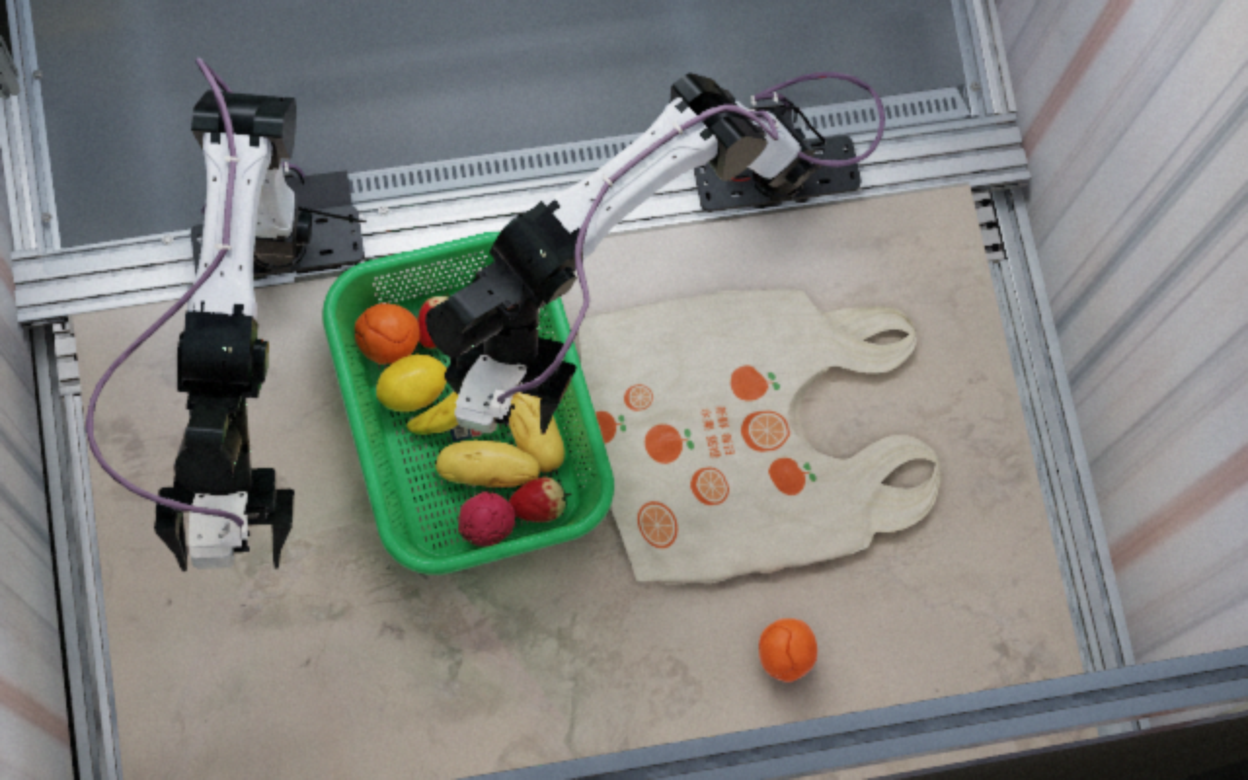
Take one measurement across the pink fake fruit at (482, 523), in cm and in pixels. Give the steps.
Actual size ~ 6.5 cm
Edges: (466, 540), (506, 499)
Apparent size = sqrt((506 - 466)**2 + (540 - 499)**2) = 57 px
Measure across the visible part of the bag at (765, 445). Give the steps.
Actual size ~ 34.2 cm
Edges: (738, 290), (787, 567)
Apparent size = sqrt((787 - 738)**2 + (567 - 290)**2) = 281 px
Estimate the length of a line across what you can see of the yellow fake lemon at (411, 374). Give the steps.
Actual size ~ 6.6 cm
Edges: (411, 354), (411, 411)
Apparent size = 411 - 354 = 57 px
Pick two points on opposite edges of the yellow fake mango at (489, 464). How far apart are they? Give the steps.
Actual size ~ 11.9 cm
Edges: (435, 464), (537, 464)
Apparent size = 537 - 435 = 102 px
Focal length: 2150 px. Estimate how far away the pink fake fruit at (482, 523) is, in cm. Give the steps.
Distance = focal length * actual size / apparent size = 2150 * 6.5 / 57 = 245.2 cm
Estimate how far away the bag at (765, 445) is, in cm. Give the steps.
Distance = focal length * actual size / apparent size = 2150 * 34.2 / 281 = 261.7 cm
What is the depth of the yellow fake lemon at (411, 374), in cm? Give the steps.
Distance = focal length * actual size / apparent size = 2150 * 6.6 / 57 = 248.9 cm
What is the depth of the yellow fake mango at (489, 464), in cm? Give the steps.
Distance = focal length * actual size / apparent size = 2150 * 11.9 / 102 = 250.8 cm
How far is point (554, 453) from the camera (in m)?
2.49
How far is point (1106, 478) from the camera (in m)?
2.57
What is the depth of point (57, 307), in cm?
255.0
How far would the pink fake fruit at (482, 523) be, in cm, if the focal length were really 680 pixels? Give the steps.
Distance = focal length * actual size / apparent size = 680 * 6.5 / 57 = 77.5 cm
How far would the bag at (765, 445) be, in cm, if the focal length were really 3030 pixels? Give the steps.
Distance = focal length * actual size / apparent size = 3030 * 34.2 / 281 = 368.8 cm
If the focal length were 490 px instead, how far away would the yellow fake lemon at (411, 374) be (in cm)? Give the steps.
Distance = focal length * actual size / apparent size = 490 * 6.6 / 57 = 56.7 cm
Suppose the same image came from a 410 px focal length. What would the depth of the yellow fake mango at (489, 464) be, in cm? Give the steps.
Distance = focal length * actual size / apparent size = 410 * 11.9 / 102 = 47.8 cm
